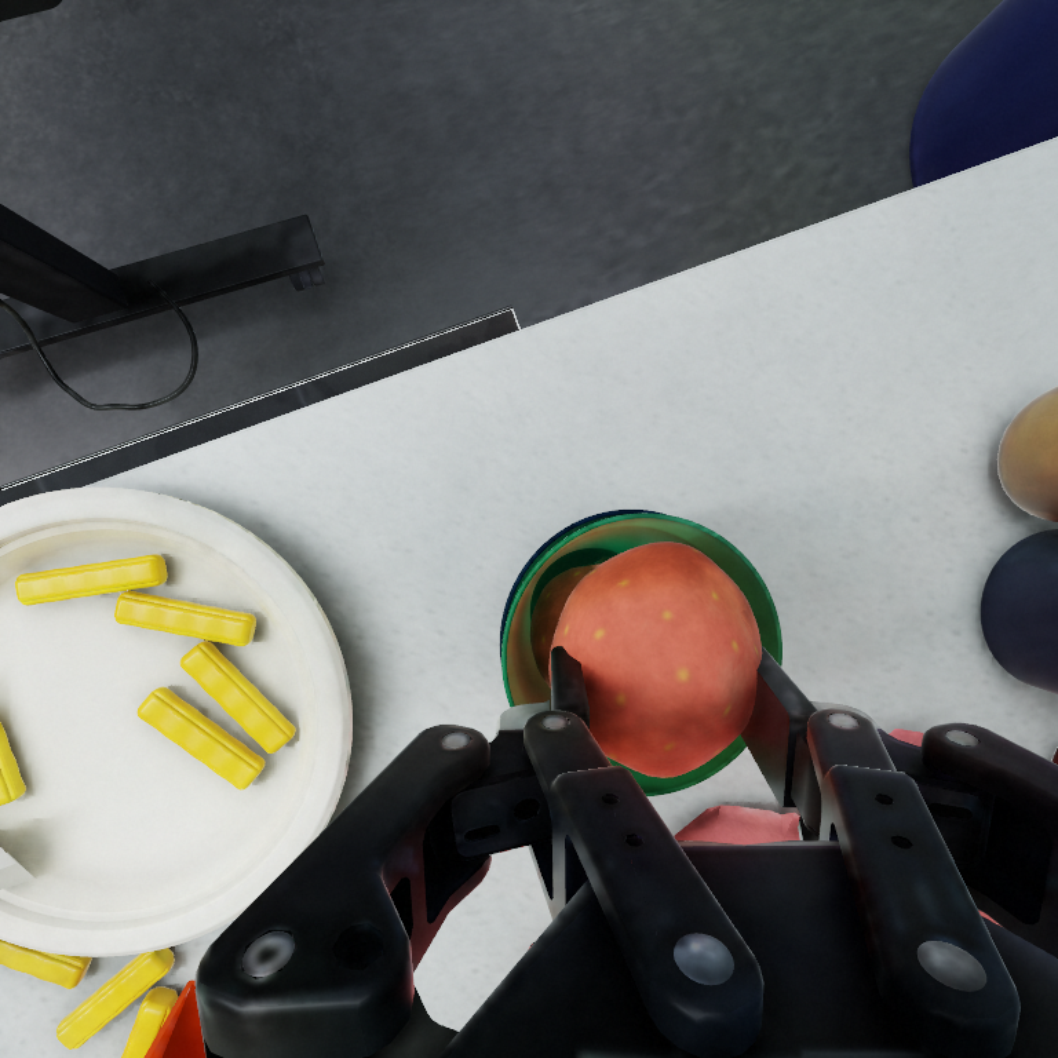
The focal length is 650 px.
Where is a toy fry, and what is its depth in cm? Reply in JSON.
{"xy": [174, 721], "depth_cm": 25.2}
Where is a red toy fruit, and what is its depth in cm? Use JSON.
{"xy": [657, 711], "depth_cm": 14.6}
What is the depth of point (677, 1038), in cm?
6.5
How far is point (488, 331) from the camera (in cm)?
33.1
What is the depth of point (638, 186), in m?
1.141
